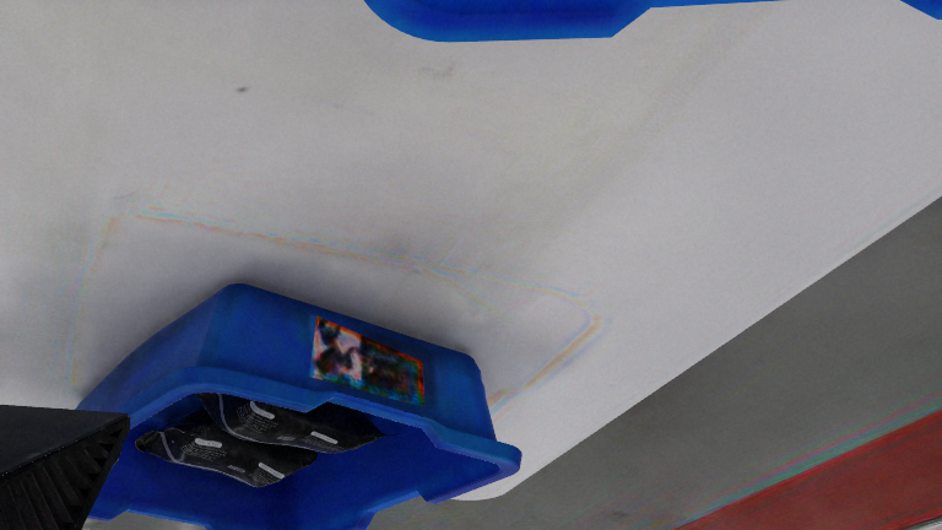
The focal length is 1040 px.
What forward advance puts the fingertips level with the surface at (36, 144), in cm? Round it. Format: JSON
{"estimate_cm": 28}
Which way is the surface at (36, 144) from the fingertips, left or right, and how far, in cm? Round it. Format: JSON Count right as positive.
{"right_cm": -18}
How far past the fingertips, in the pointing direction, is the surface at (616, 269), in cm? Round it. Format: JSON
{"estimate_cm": 42}
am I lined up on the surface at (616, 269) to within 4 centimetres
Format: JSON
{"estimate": false}
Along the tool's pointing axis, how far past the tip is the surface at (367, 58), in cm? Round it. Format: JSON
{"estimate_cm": 25}
